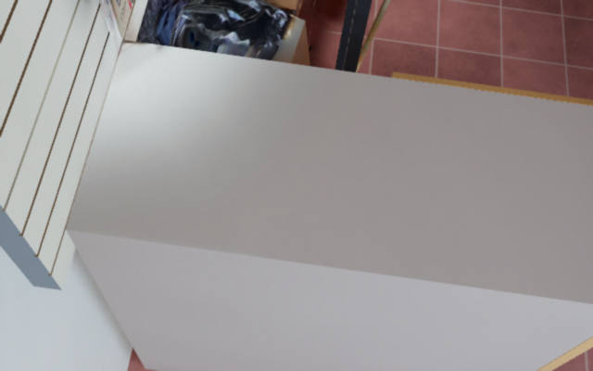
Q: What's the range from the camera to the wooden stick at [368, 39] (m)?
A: 2.45 metres
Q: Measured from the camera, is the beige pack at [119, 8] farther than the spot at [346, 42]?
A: nope
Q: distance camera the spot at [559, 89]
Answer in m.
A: 3.26 metres
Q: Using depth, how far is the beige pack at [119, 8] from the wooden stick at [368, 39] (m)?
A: 1.17 metres
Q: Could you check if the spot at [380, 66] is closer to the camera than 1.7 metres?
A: nope
